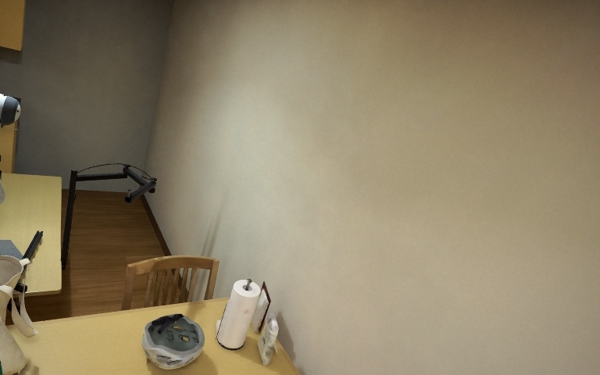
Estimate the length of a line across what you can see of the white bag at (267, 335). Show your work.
Real size ≈ 21.3 cm
Opposite edges: (266, 364), (269, 314)
Size in the image = sqrt((269 - 266)^2 + (364 - 314)^2) = 50 px
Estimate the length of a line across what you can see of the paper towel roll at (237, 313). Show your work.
Real size ≈ 12.3 cm
Opposite edges: (225, 309), (252, 318)
Size in the image = sqrt((252 - 225)^2 + (318 - 309)^2) = 28 px
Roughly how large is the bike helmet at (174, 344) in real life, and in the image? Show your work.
Real size ≈ 21.5 cm
Opposite edges: (162, 316), (184, 365)
Size in the image = sqrt((184 - 162)^2 + (365 - 316)^2) = 54 px
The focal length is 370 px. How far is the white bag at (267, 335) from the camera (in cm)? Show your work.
Depth = focal length * real size / size in the image = 370 * 21.3 / 50 = 157.6 cm
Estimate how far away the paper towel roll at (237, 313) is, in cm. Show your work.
Depth = focal length * real size / size in the image = 370 * 12.3 / 28 = 162.5 cm
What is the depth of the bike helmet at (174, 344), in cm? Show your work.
Depth = focal length * real size / size in the image = 370 * 21.5 / 54 = 147.3 cm
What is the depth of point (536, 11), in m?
1.000
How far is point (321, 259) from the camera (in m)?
1.646
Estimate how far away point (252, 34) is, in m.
2.336
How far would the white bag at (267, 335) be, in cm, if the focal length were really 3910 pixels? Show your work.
Depth = focal length * real size / size in the image = 3910 * 21.3 / 50 = 1665.7 cm
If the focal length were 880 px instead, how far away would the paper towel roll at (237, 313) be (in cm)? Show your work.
Depth = focal length * real size / size in the image = 880 * 12.3 / 28 = 386.6 cm
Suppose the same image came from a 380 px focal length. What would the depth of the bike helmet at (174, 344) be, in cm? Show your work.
Depth = focal length * real size / size in the image = 380 * 21.5 / 54 = 151.3 cm
